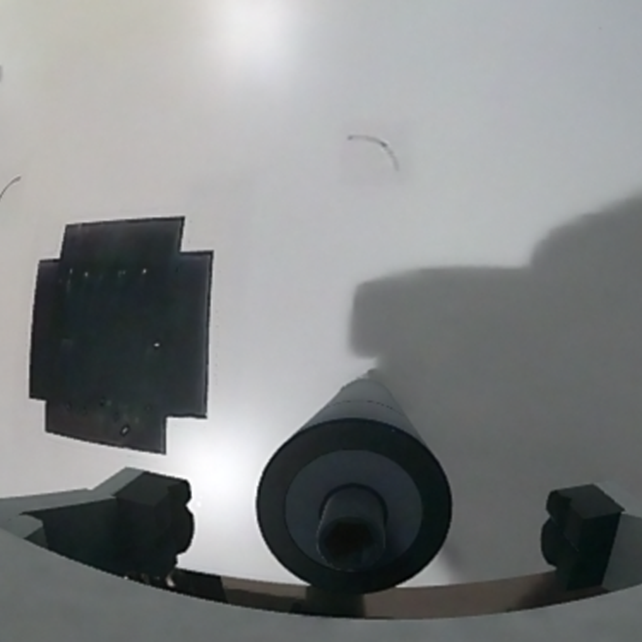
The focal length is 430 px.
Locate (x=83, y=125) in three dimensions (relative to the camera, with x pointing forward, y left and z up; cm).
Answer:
(28.8, 19.6, 14.8)

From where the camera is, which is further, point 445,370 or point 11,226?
point 11,226

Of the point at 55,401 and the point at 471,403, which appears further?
the point at 55,401

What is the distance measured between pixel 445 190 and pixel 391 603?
1.04 metres

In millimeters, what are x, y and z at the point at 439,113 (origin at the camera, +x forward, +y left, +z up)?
(254, -77, 135)

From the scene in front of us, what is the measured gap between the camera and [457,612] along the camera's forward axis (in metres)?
0.90

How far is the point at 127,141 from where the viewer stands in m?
0.28

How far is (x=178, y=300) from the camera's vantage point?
0.855ft

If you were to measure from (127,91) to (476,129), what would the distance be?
267 millimetres

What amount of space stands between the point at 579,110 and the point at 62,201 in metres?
0.39

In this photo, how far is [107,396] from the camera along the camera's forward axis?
0.853 ft

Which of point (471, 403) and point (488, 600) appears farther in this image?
point (488, 600)

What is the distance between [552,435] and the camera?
22.5 centimetres

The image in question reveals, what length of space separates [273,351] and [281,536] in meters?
0.18

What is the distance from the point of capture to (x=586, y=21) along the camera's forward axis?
0.25 meters

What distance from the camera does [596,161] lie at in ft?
0.78

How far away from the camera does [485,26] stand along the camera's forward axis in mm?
258

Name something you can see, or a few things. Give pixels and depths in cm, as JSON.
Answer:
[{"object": "black cylinder", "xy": [360, 480], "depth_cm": 7.0}]
